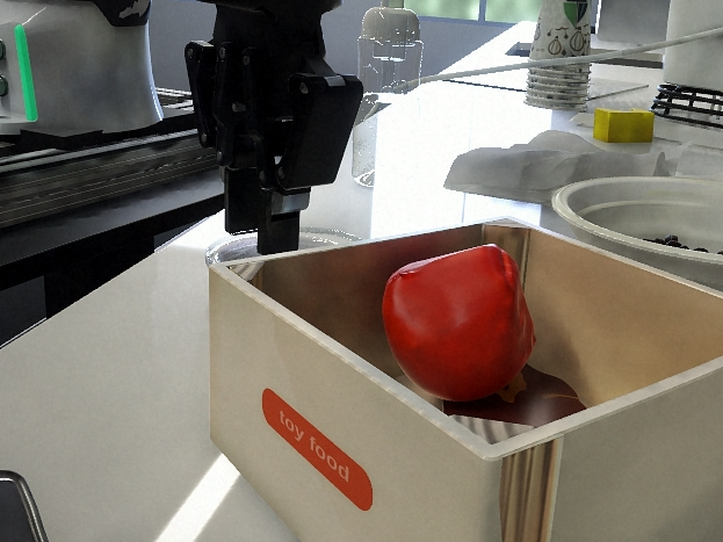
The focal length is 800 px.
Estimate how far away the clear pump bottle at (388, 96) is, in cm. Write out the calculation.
Actual size ≈ 10.6 cm
Edge pixels: (383, 186), (391, 43)
Size in the image = √((391 − 383)² + (186 − 43)²) = 143 px
Distance = focal length × actual size ÷ size in the image = 800 × 10.6 ÷ 143 = 59.3 cm
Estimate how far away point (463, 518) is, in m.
0.166
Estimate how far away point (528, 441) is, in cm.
16.6
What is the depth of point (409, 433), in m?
0.178
